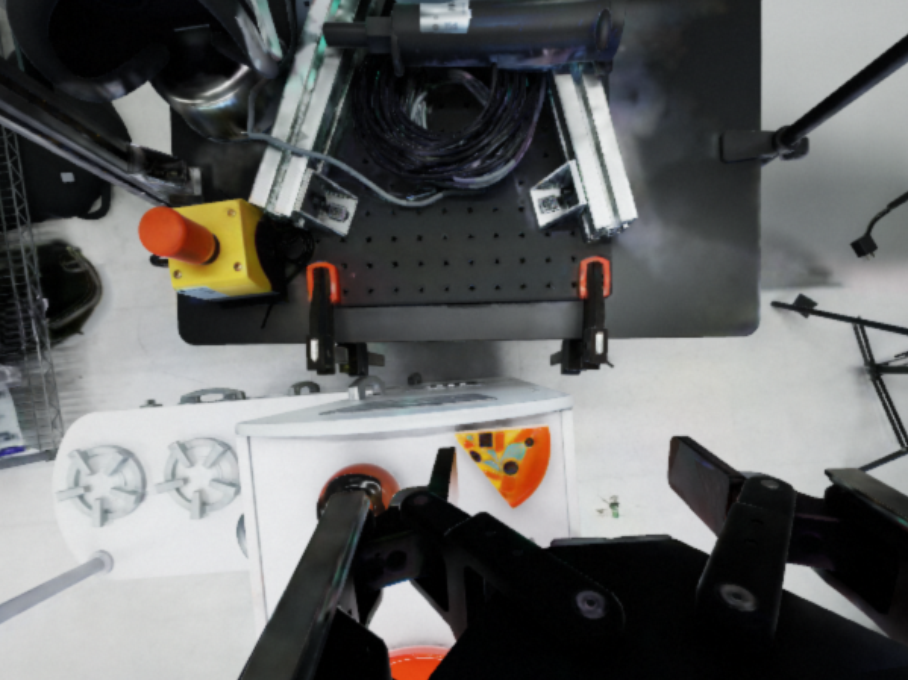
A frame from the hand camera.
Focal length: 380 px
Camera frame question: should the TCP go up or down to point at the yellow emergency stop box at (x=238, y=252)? up
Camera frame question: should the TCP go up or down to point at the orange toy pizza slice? down
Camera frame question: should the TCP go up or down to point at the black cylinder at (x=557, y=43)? up
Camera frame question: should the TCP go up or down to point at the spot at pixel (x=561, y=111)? up
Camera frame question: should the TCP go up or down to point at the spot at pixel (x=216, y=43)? up
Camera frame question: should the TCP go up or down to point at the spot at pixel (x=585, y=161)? up
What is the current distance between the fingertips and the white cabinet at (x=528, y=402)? 9.2 cm
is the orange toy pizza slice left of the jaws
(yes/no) yes
